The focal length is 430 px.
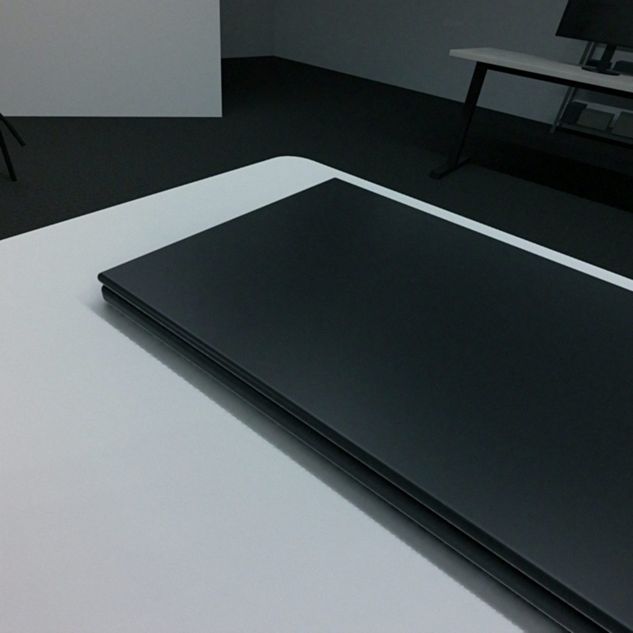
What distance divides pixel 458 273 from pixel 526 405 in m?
0.11

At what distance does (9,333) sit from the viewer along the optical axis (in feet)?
0.70

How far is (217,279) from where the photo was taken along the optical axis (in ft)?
0.78

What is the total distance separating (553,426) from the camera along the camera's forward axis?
18.3 centimetres

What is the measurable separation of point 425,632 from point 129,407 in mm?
141

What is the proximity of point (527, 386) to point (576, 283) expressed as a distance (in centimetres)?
12.4

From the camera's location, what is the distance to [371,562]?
149mm

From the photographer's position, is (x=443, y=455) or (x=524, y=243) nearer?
(x=443, y=455)

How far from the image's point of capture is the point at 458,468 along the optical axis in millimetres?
161

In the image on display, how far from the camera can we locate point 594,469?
0.17 meters

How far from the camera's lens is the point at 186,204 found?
347 millimetres

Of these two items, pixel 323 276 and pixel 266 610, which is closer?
pixel 266 610

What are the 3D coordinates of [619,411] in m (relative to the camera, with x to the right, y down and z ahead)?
(0.138, 0.043, 0.195)

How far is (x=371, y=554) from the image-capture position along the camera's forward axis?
0.15m

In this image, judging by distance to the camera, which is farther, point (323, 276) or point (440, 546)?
point (323, 276)

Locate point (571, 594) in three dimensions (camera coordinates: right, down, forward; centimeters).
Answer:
(7.8, 8.5, 13.1)

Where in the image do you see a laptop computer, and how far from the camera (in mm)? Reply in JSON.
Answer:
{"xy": [357, 293], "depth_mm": 243}

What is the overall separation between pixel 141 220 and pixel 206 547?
0.804 feet
